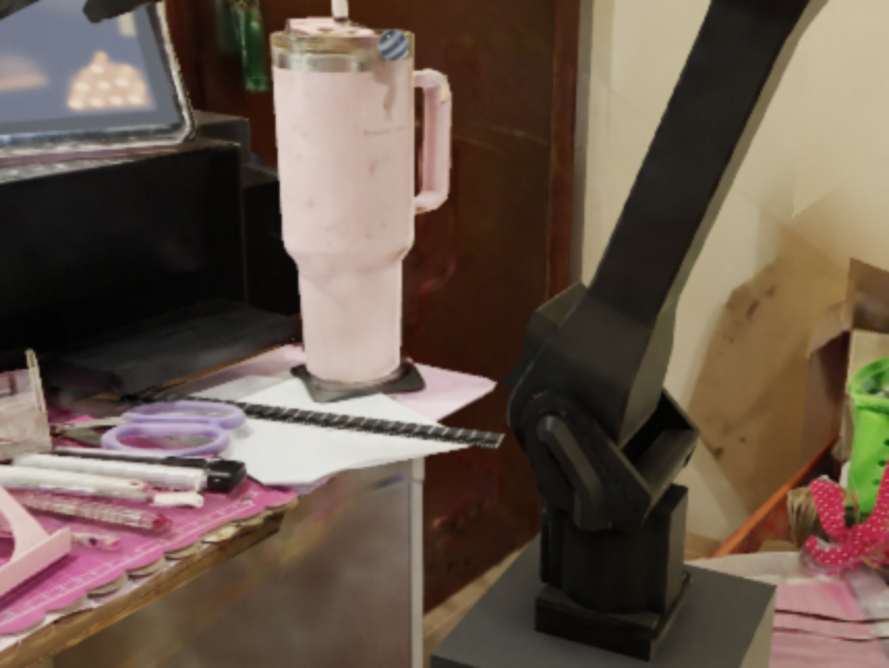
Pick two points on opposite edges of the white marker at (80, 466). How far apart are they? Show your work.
True size ≈ 8.6 cm
Edges: (12, 460), (142, 473)
Apparent size = sqrt((142 - 12)^2 + (473 - 460)^2) = 131 px
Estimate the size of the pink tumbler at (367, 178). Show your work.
True size ≈ 25.8 cm
Edges: (357, 22), (381, 377)
Apparent size = sqrt((381 - 357)^2 + (377 - 22)^2) = 356 px
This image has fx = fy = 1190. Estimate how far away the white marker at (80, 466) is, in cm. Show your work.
Depth = focal length * true size / apparent size = 1190 * 8.6 / 131 = 78.1 cm
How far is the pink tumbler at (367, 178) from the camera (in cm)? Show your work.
Depth = focal length * true size / apparent size = 1190 * 25.8 / 356 = 86.2 cm
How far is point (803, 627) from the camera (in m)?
1.241
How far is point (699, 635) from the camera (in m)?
0.604
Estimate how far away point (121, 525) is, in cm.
69.5
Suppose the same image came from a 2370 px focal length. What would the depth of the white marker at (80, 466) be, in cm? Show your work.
Depth = focal length * true size / apparent size = 2370 * 8.6 / 131 = 155.6 cm
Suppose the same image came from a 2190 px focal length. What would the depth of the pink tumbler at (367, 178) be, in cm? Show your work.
Depth = focal length * true size / apparent size = 2190 * 25.8 / 356 = 158.7 cm
